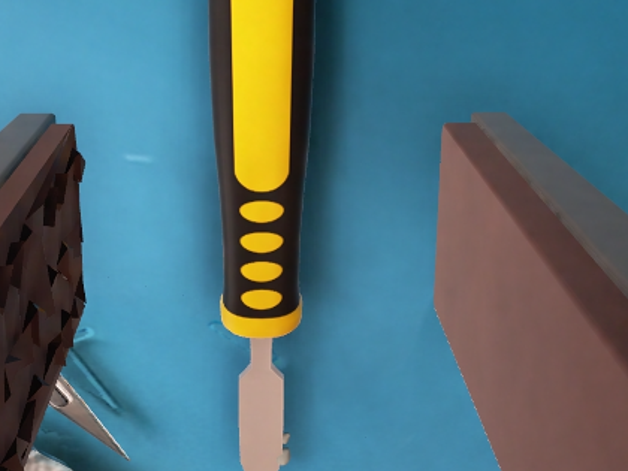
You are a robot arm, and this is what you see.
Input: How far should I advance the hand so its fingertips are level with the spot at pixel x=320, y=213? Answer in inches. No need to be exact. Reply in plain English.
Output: Along where the gripper points, the separation between its tips and the spot at pixel x=320, y=213 is 1 in.
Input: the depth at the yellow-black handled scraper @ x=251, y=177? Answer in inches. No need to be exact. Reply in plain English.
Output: The distance from the camera to the yellow-black handled scraper @ x=251, y=177 is 4 in.
